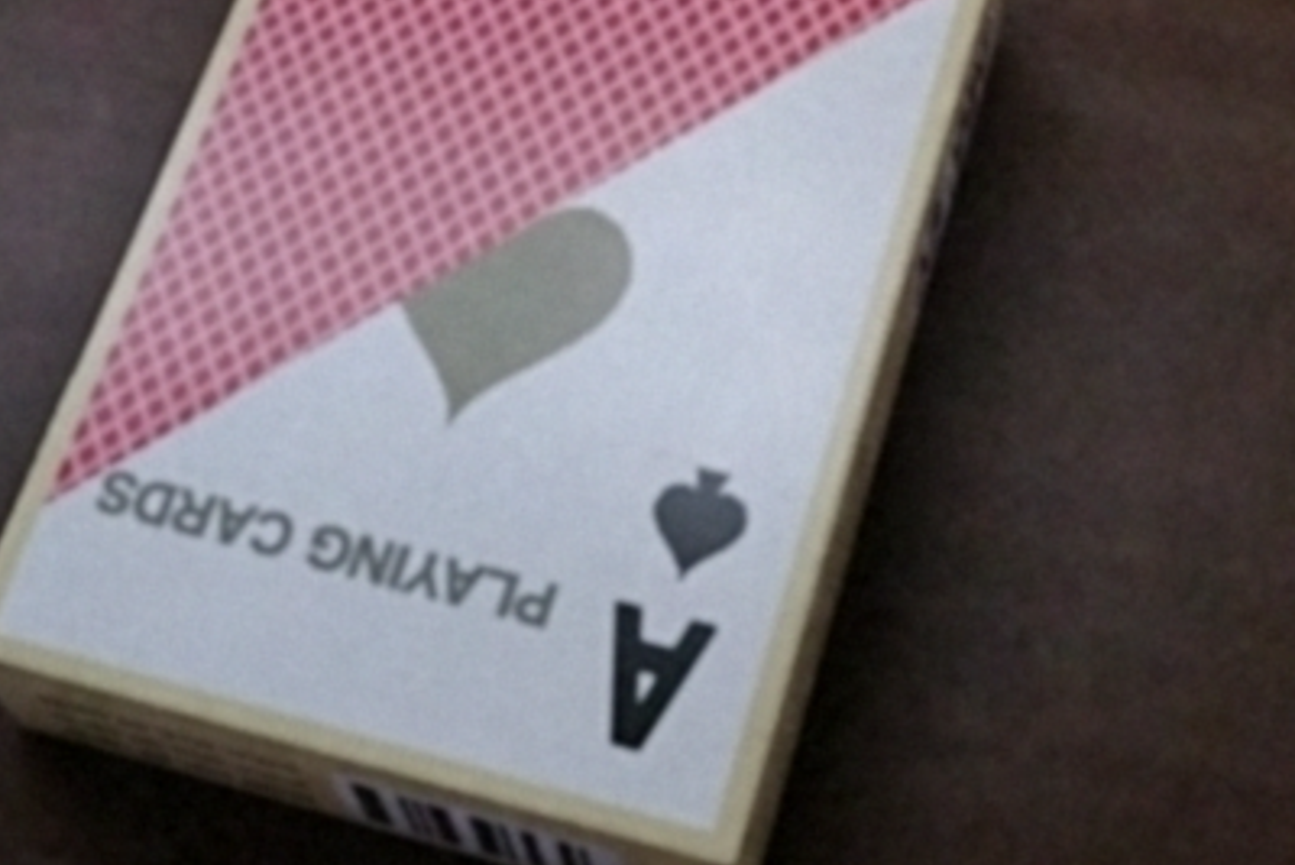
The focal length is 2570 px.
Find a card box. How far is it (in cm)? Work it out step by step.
Position in the image: (312, 516)
Edge pixels: (144, 210), (886, 422)
Size in pixels = sqrt((886 - 144)^2 + (422 - 210)^2) = 772 px
Actual size: about 6.6 cm
Depth = focal length * actual size / size in pixels = 2570 * 6.6 / 772 = 22.0 cm
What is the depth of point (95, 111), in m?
0.250
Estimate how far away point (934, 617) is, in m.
0.218
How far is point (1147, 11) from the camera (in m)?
0.243
